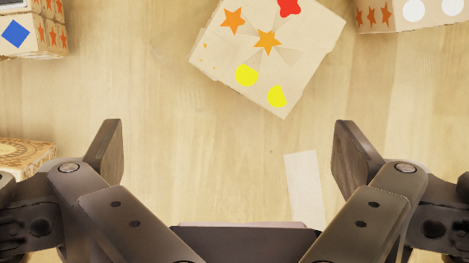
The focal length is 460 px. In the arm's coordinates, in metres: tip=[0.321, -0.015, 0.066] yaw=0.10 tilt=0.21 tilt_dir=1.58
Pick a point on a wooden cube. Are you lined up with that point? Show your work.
Wooden cube: at (275, 68)
Where the gripper would land: (216, 101)
Gap right in the picture ≈ 0.025 m
Gap up in the picture ≈ 0.024 m
Picture right, in the arm's axes = (cos(yaw), sin(yaw)) = (cos(0.10), sin(0.10)) = (0.995, 0.100)
Picture up, in the arm's axes = (-sin(yaw), cos(yaw)) = (-0.100, 0.995)
Move = gap right * picture right + gap up * picture up = 0.025 * (0.995, 0.100) + 0.024 * (-0.100, 0.995) = (0.022, 0.026) m
Target = tip + move = (0.321, -0.015) + (0.022, 0.026) = (0.343, 0.011) m
Distance to move = sqrt(0.022^2 + 0.026^2) = 0.034 m
Lined up (within 0.02 m)? 0.034 >= 0.02, so no
